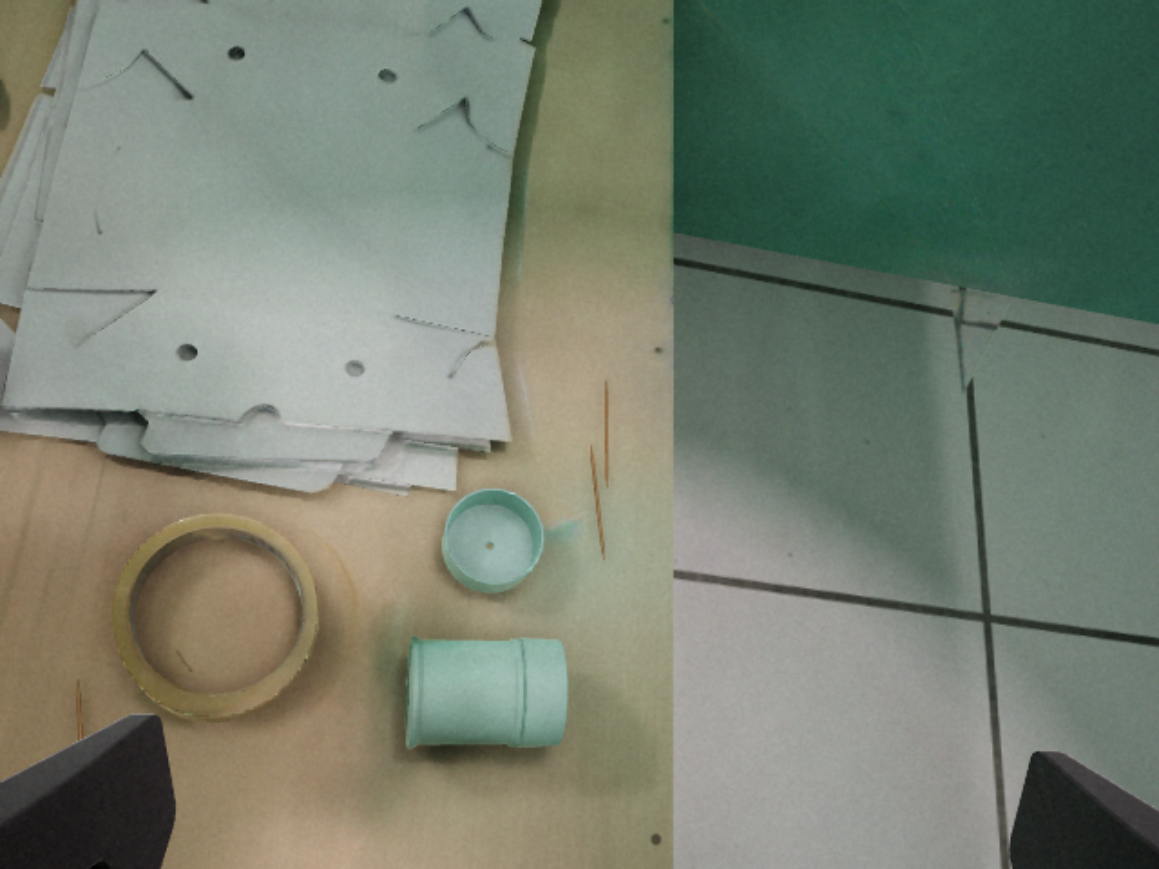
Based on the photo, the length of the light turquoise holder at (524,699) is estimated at eight centimetres.
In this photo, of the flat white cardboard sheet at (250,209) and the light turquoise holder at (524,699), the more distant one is the flat white cardboard sheet.
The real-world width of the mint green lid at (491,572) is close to five centimetres.
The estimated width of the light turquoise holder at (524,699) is four centimetres.
